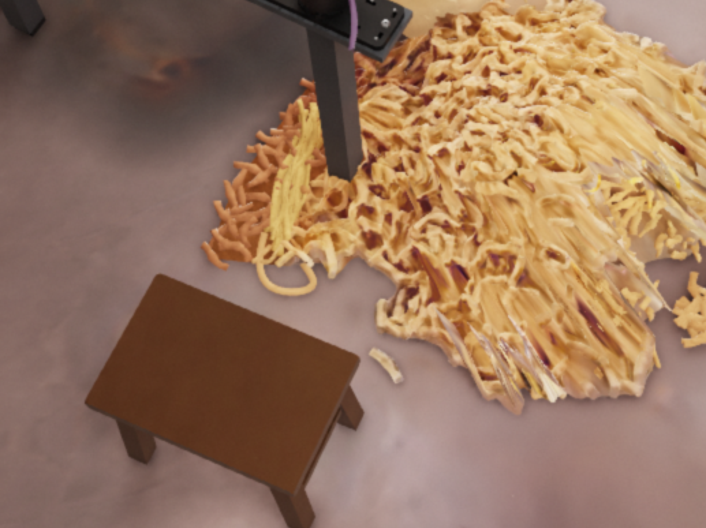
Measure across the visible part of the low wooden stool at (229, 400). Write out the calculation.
Physical size ≈ 30.8 cm
Opposite edges: (114, 349), (327, 443)
Size in the image = sqrt((327 - 114)^2 + (443 - 349)^2) = 233 px
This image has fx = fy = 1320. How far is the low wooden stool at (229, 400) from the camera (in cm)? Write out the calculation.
Depth = focal length * physical size / size in the image = 1320 * 30.8 / 233 = 174.5 cm
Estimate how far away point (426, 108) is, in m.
2.067
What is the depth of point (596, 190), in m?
1.878
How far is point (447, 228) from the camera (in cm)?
199.1
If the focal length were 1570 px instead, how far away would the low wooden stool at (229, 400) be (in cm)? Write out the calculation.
Depth = focal length * physical size / size in the image = 1570 * 30.8 / 233 = 207.5 cm
